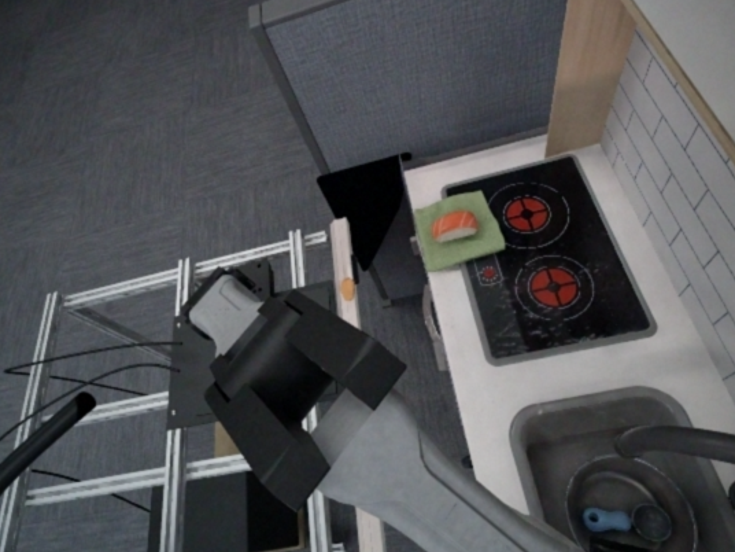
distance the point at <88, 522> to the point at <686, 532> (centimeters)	139
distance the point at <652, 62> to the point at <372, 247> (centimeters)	66
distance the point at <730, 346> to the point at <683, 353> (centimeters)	5
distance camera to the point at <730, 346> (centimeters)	49
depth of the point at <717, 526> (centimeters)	48
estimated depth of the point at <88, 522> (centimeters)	126
